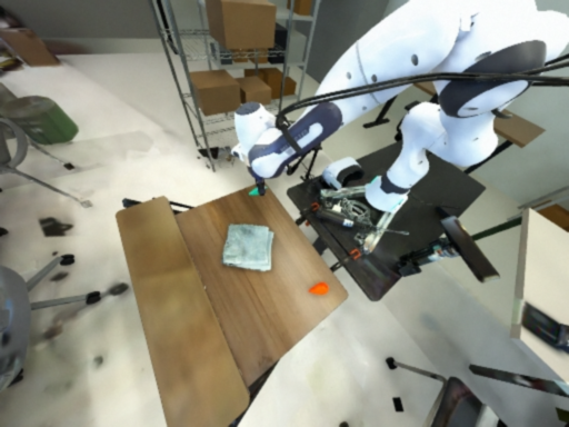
**How far from the camera would you say the enabling switch at pixel column 322, row 212 is?**
Roughly 29.0 inches.

**distance camera the light blue towel at pixel column 242, row 239**
Roughly 26.0 inches.

**Who is nearer to the camera, the surface at column 363, row 333 or the surface at column 141, row 240?**
The surface at column 141, row 240.

**From this vantage point, how far off is the office chair at pixel column 19, row 309?**
Roughly 29.4 inches.

